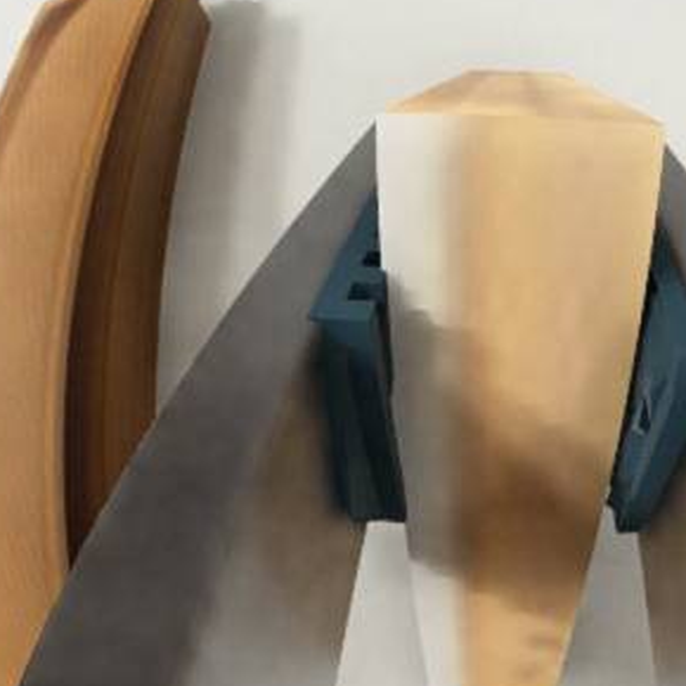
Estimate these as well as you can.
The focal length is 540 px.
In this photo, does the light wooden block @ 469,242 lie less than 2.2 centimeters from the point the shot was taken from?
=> no
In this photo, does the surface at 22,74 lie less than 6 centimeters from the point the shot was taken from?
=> no
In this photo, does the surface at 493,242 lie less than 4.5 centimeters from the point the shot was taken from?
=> yes
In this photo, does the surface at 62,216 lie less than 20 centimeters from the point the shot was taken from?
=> yes
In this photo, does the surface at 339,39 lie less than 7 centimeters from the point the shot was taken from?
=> no
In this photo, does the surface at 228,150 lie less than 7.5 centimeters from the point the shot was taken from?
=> no
